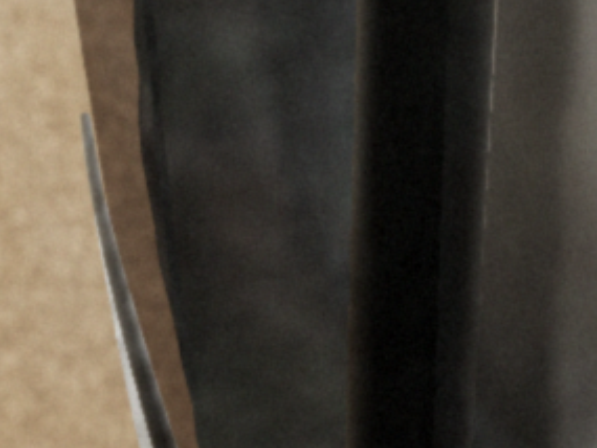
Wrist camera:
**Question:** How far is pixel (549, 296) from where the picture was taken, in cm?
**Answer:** 6.9 cm

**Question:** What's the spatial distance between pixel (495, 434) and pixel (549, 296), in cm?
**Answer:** 0.9 cm

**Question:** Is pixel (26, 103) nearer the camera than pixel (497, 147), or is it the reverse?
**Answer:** pixel (497, 147)

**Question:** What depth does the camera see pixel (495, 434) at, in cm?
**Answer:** 6.3 cm

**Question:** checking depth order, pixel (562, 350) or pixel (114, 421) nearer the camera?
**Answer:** pixel (562, 350)

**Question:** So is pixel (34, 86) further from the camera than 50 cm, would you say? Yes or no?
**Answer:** yes

